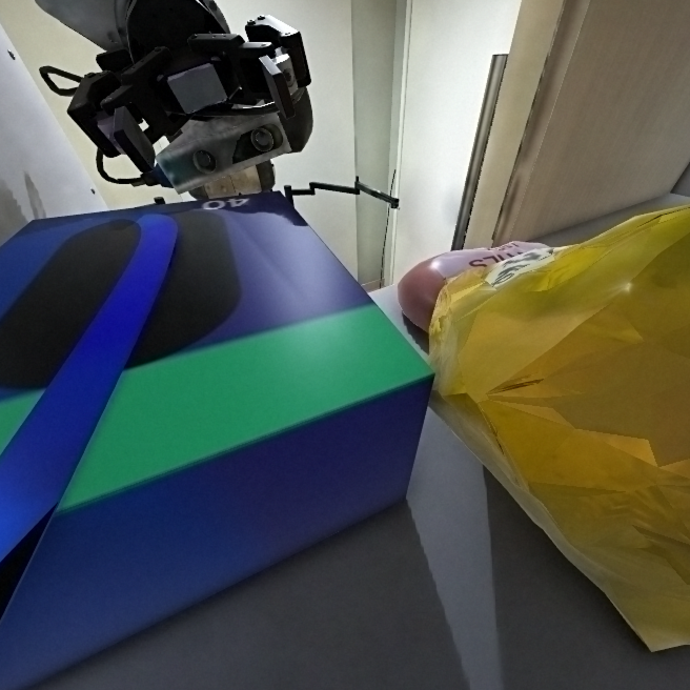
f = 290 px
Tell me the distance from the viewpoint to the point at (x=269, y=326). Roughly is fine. 3 inches
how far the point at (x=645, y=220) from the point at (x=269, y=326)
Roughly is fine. 4 inches
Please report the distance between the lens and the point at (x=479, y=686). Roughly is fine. 3 inches
